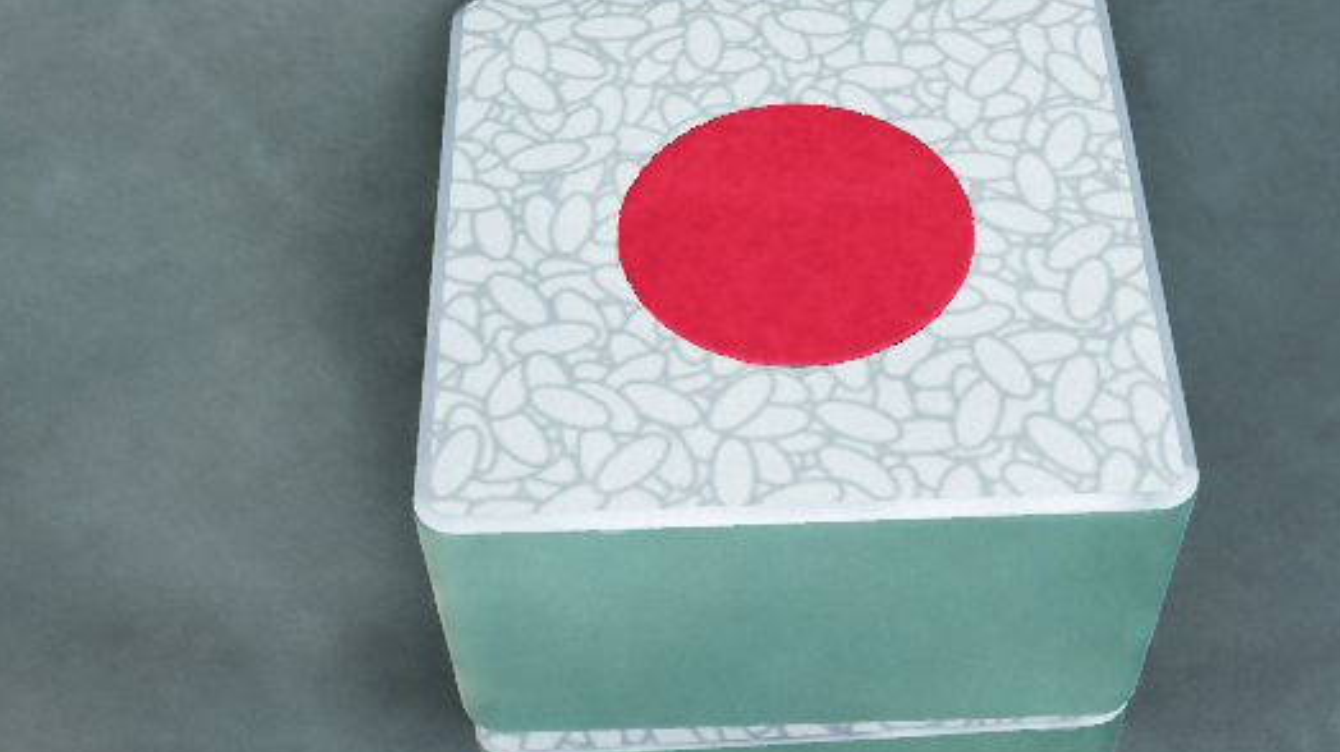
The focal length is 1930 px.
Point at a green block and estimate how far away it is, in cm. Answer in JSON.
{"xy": [893, 492], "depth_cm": 8.9}
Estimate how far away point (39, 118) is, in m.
0.120
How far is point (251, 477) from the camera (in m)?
0.150
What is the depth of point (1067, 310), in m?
0.095
